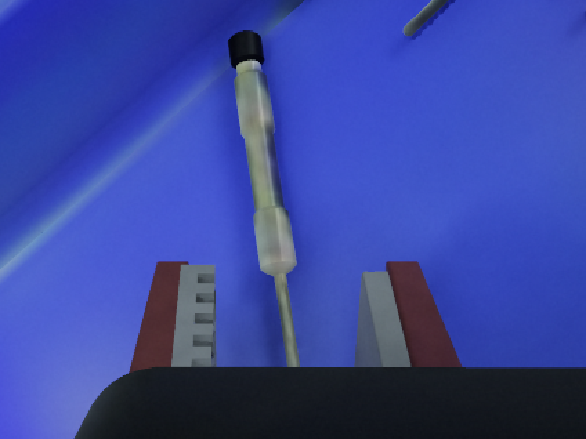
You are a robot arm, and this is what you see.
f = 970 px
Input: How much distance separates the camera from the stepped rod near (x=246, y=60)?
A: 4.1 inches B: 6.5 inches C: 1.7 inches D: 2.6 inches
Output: B: 6.5 inches
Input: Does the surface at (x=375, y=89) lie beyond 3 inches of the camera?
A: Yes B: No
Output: A: Yes
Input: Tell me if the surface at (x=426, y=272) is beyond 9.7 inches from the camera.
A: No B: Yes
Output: A: No
